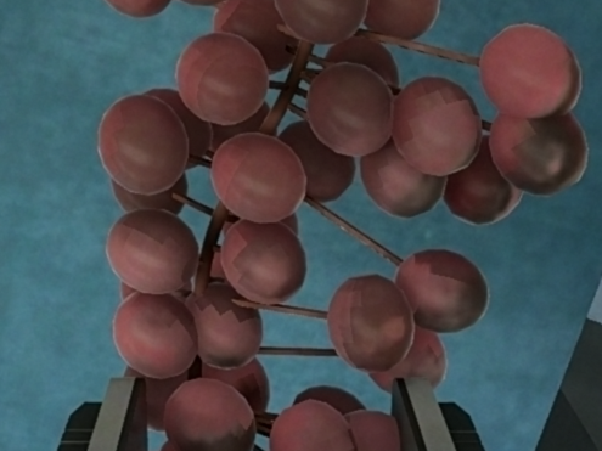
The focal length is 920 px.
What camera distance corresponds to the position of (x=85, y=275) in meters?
0.333

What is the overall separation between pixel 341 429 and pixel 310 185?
51mm

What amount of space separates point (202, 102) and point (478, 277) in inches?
2.59

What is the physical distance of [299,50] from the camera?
0.185m

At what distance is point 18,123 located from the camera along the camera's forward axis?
31.5 cm

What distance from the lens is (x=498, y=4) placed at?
0.307 metres

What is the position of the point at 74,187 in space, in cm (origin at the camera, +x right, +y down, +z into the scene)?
(-8.1, -1.4, 32.3)

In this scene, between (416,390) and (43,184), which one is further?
(43,184)

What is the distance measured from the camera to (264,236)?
0.612ft

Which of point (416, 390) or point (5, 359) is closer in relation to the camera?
point (416, 390)

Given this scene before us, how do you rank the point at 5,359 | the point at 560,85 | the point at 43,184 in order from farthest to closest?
the point at 5,359 > the point at 43,184 > the point at 560,85

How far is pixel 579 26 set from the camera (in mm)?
310

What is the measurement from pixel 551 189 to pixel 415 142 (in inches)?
1.04

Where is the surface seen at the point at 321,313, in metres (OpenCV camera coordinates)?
(0.004, 0.018, 0.188)

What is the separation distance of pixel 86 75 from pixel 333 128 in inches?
6.33

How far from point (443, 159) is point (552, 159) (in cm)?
2.0

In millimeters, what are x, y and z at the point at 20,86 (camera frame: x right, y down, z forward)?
(-97, -48, 311)

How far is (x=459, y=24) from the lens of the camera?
12.15 inches

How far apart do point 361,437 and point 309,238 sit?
15.2 cm

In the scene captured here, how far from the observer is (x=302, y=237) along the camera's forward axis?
33.1 centimetres

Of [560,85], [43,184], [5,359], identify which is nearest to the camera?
[560,85]

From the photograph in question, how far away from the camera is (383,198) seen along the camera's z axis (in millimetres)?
183
